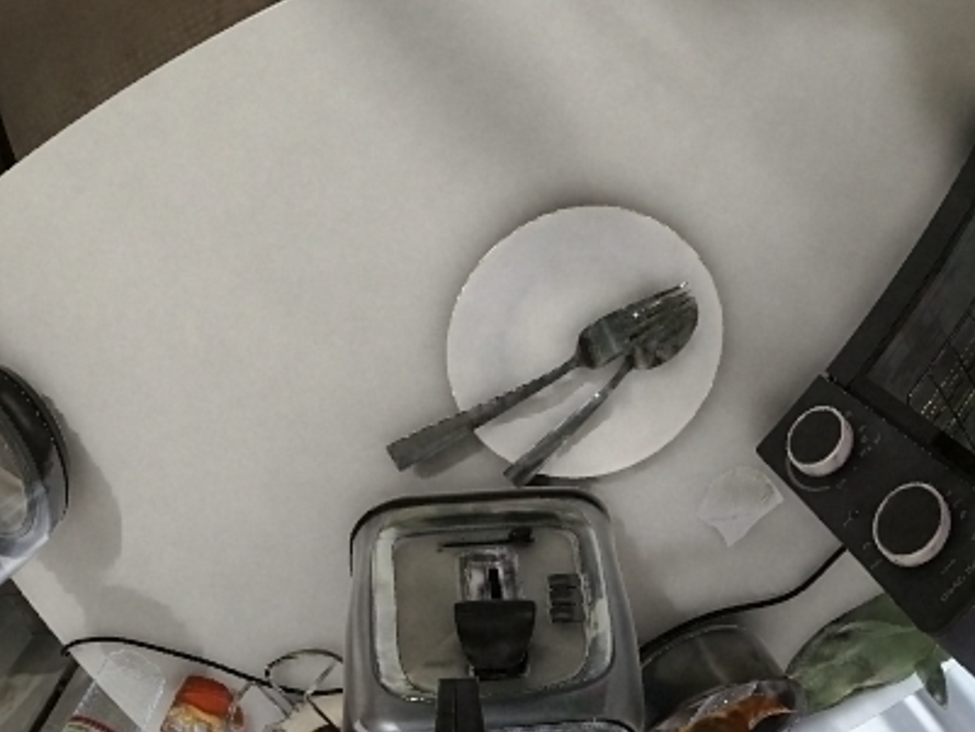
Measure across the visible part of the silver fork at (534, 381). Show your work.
True size ≈ 20.7 cm
Opposite edges: (396, 465), (689, 289)
Size in the image = sqrt((689 - 396)^2 + (465 - 289)^2) = 342 px
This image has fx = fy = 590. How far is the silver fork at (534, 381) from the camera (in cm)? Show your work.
Distance = focal length * true size / size in the image = 590 * 20.7 / 342 = 35.7 cm
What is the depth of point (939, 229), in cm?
29.8
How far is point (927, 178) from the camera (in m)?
0.33
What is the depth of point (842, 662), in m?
0.41
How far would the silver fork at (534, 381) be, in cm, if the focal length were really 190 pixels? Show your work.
Distance = focal length * true size / size in the image = 190 * 20.7 / 342 = 11.5 cm
